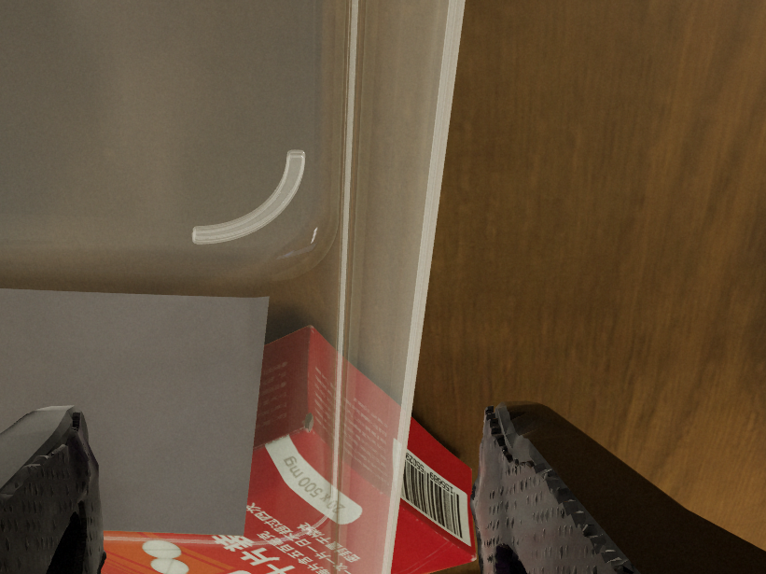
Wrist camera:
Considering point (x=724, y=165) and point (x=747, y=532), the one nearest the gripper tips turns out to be point (x=724, y=165).
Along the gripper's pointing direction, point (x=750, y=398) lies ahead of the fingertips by 0.11 meters.
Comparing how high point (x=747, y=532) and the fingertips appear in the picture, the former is lower.
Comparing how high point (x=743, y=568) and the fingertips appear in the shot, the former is lower.
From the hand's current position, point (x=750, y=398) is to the right.
